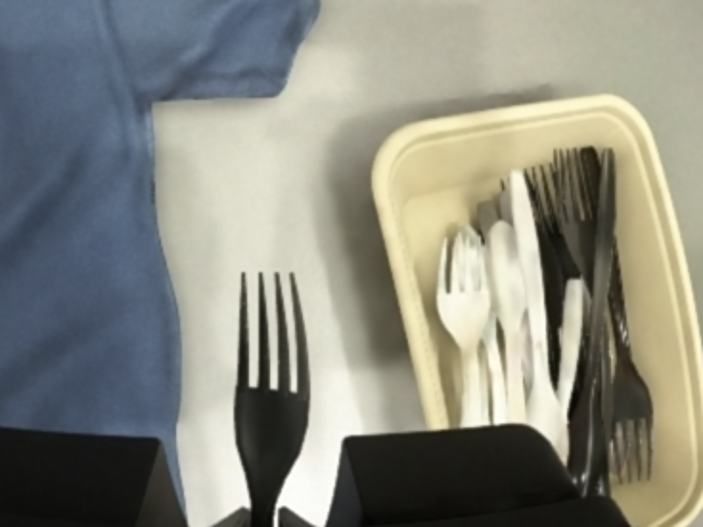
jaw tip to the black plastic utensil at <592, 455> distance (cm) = 17.3
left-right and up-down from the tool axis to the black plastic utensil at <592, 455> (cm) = right by 15.4, then down by 5.1
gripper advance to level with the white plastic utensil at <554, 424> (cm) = 6.8
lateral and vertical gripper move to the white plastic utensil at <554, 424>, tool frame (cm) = right by 13.1, then down by 3.5
